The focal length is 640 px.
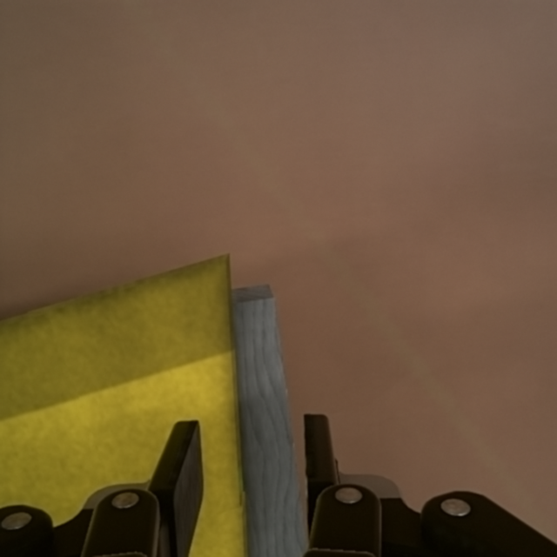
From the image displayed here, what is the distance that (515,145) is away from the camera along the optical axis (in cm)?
28.0

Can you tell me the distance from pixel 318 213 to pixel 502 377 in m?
0.118

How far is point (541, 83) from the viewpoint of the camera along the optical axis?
27.5cm

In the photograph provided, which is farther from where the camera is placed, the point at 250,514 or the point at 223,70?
the point at 223,70

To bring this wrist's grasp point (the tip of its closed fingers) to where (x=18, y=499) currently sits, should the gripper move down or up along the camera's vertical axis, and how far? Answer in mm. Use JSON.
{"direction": "down", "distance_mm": 20}

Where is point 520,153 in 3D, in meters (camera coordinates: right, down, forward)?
(0.107, -0.055, 0.280)

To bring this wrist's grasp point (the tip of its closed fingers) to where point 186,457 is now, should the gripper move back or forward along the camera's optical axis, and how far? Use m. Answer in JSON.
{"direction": "back", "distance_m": 0.022}

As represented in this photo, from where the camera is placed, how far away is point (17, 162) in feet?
0.852

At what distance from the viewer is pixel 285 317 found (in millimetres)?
284

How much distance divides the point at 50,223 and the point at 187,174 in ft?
0.200

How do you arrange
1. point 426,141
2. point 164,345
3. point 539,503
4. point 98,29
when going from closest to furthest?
point 164,345 → point 98,29 → point 426,141 → point 539,503

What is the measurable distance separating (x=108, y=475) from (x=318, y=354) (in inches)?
4.89

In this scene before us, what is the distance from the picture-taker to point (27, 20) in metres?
0.250

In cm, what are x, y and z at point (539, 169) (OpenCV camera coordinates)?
(11.6, -4.9, 28.3)

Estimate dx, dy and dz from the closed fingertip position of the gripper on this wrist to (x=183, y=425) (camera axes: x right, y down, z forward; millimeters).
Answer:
(-17, -9, -8)

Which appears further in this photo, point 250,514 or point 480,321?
point 480,321

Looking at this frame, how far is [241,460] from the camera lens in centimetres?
19.6

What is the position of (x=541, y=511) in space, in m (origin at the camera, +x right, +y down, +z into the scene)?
(0.131, 0.116, 0.317)

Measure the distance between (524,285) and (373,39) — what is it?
0.130 meters

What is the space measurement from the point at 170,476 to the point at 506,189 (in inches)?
8.32

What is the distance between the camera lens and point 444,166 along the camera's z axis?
278 millimetres

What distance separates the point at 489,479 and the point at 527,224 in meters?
0.126

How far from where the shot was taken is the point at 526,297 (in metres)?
0.294

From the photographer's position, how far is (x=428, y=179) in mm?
279

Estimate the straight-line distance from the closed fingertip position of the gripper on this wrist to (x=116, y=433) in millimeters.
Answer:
46

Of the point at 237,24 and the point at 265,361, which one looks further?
the point at 237,24

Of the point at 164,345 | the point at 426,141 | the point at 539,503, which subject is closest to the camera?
the point at 164,345
